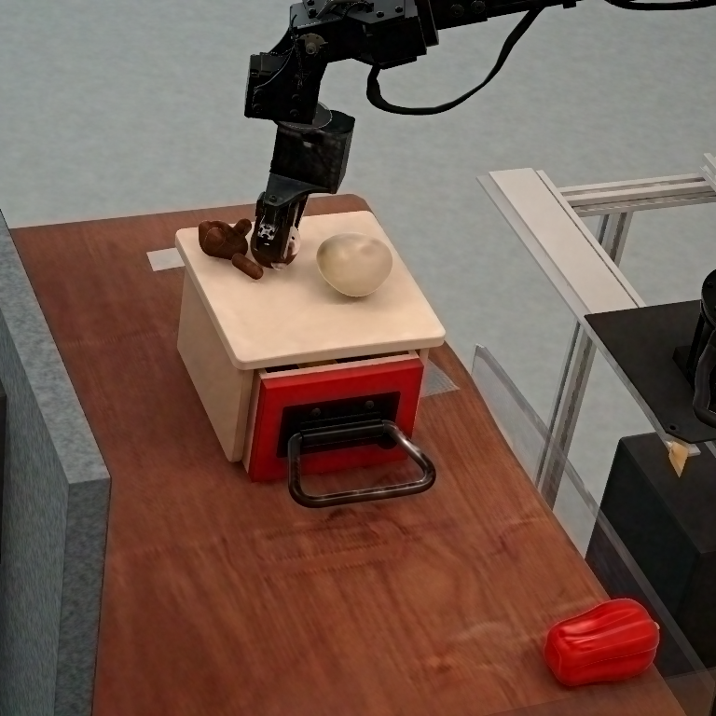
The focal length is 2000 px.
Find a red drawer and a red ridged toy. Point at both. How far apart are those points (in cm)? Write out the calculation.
Red drawer: pixel (365, 405), depth ≈ 135.8 cm
Red ridged toy: pixel (598, 646), depth ≈ 124.8 cm
Gap across the image ≈ 20.7 cm
Depth gap = 135.8 - 124.8 = 11.0 cm
Distance = √(gap across the image² + depth gap²) = √(20.7² + 11.0²) = 23.4 cm
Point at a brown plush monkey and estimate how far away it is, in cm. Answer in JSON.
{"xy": [215, 234], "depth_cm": 137.8}
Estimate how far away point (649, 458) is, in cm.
184.1
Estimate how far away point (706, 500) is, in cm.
180.6
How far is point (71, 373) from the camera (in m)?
1.436
